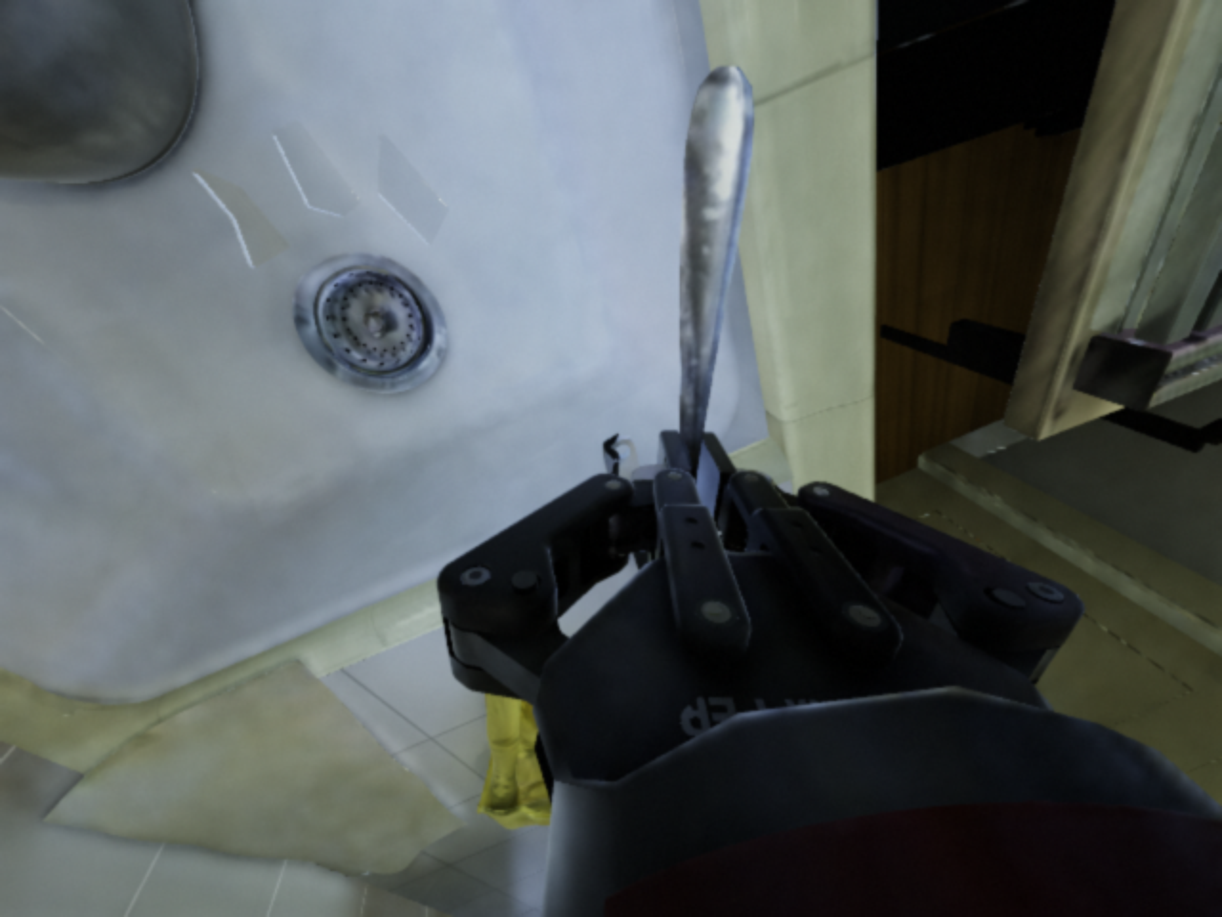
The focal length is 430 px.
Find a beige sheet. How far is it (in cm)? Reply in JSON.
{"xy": [294, 759], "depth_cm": 31.6}
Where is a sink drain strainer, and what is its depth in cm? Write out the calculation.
Location: (384, 304)
Opposite edges: (369, 266), (369, 373)
Size in pixels = 373 − 266 = 107 px
Real size ≈ 8.7 cm
Distance = focal length × real size ÷ size in pixels = 430 × 8.7 ÷ 107 = 35.0 cm
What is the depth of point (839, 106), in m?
0.177
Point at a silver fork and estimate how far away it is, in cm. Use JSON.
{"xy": [718, 209], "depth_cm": 13.4}
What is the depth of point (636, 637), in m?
0.075
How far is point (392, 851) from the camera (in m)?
0.402
